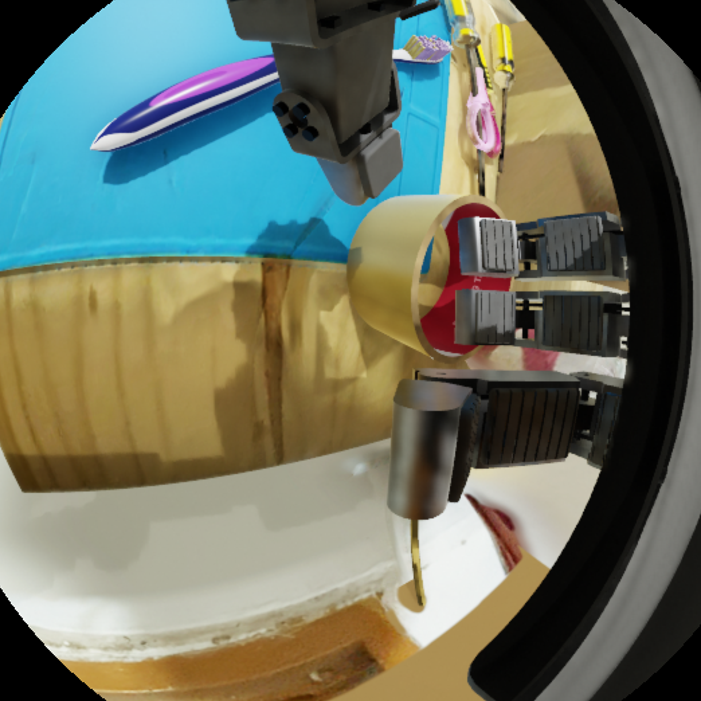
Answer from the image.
Give me the depth of pixel x=394, y=159.
7.9 cm
Is the pink scissors seen at x=493, y=136 more distant from the camera than 7 cm? Reply YES or NO.
YES
please estimate depth for the clear yellow screwdriver seen at x=472, y=38
10.7 cm
Is pixel x=571, y=273 nearer than 4 cm to the camera or not? Reply YES or NO.
NO
closer to camera: pixel x=560, y=333 or pixel x=677, y=331?
pixel x=677, y=331
What depth does the camera see pixel x=160, y=188 at?
9.0 cm
